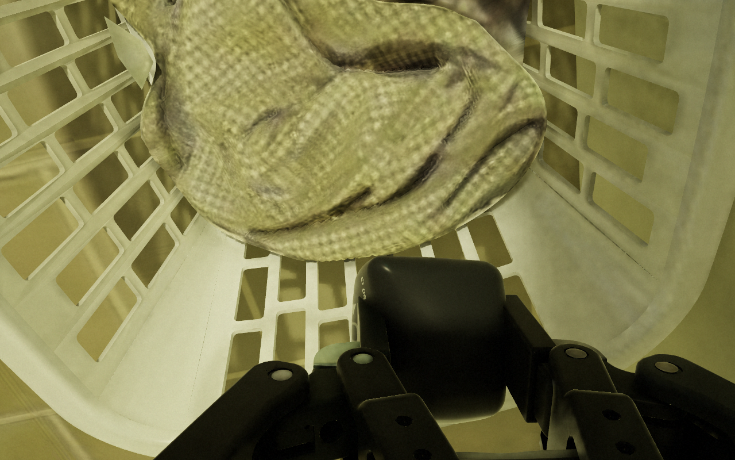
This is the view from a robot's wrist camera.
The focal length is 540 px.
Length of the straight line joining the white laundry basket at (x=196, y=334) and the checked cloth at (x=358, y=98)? Roughly 212 mm.
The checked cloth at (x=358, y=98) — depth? Roughly 389 mm.
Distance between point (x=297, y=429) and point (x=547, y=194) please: Roughly 347 mm.
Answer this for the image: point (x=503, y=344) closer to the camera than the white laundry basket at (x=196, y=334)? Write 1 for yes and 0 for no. 1
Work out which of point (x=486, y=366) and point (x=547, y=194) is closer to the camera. Point (x=486, y=366).
